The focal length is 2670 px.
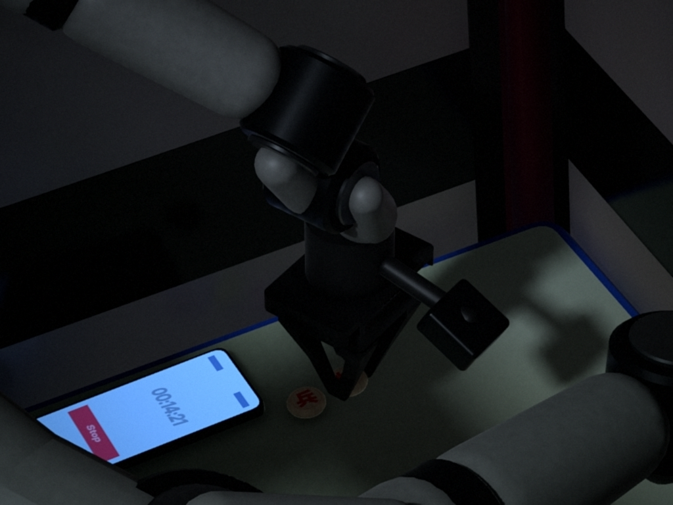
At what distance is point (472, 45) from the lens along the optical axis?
1853mm

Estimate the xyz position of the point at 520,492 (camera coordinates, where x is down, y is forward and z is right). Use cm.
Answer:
(10.3, 115.3, 7.9)

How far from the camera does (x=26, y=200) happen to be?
1.775m

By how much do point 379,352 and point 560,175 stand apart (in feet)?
0.852

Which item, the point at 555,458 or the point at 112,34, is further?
the point at 112,34

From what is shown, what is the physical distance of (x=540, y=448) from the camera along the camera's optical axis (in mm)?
1172

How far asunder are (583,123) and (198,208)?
27.7 centimetres

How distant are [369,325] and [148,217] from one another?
22.2cm

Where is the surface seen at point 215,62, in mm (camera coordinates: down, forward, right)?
(-109, 1531, -69)

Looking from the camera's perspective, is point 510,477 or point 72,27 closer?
point 510,477

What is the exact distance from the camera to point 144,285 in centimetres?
185.8

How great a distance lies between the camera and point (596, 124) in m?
1.853

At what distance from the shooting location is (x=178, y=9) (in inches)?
60.11

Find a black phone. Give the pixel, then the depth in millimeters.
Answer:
[131, 411], 1822 millimeters

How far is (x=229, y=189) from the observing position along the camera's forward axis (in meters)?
1.840

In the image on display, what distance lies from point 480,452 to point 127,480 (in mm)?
166

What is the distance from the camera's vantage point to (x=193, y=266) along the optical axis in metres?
1.867
